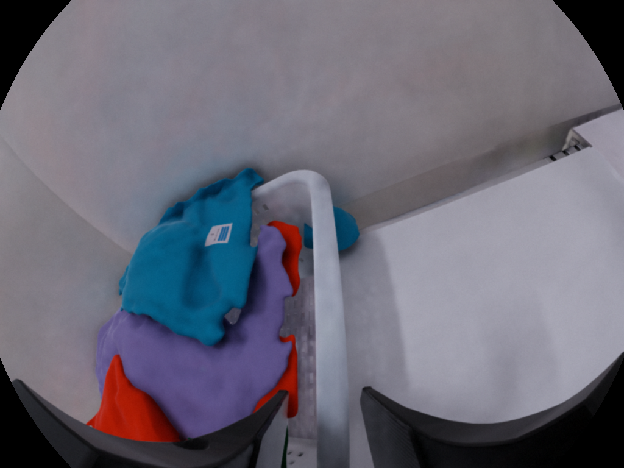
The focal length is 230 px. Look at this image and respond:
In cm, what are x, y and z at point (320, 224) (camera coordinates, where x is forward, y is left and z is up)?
(13.9, -0.5, 0.6)

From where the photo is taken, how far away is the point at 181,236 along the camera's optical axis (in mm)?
166

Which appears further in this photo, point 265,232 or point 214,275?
point 265,232

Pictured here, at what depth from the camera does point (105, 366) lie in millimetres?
139

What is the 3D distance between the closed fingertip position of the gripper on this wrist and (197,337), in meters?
0.083

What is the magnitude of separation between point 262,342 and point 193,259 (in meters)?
0.083

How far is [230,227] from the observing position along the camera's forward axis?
6.99 inches

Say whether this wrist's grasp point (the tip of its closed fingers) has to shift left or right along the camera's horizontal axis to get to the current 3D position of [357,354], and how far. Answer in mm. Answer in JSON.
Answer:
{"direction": "right", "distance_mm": 32}

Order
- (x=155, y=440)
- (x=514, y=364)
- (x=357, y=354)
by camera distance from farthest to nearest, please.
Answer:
1. (x=357, y=354)
2. (x=514, y=364)
3. (x=155, y=440)

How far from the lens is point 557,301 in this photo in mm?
103

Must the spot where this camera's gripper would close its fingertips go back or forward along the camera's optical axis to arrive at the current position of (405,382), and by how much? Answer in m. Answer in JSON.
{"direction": "forward", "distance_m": 0.045}

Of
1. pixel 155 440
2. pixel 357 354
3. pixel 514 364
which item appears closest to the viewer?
pixel 155 440

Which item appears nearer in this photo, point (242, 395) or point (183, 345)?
point (242, 395)

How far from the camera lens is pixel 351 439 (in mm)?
133

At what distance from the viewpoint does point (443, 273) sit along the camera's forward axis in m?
0.177

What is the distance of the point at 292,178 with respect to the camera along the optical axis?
18.5cm

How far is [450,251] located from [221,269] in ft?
0.619

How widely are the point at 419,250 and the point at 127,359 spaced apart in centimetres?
27.3

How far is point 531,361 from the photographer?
0.097m

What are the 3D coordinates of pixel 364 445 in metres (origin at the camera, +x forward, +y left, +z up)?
(0.126, -0.042, -0.167)

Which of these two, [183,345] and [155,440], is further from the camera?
[183,345]

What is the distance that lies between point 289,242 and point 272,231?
1.5 cm

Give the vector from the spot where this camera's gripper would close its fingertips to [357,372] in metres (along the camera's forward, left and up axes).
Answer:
(0.070, -0.032, -0.040)

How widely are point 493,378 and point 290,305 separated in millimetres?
206

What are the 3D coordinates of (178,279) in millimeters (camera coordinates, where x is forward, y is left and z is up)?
(140, 92, -31)

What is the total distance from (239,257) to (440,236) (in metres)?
0.178

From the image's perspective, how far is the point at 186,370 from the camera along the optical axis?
12.1cm
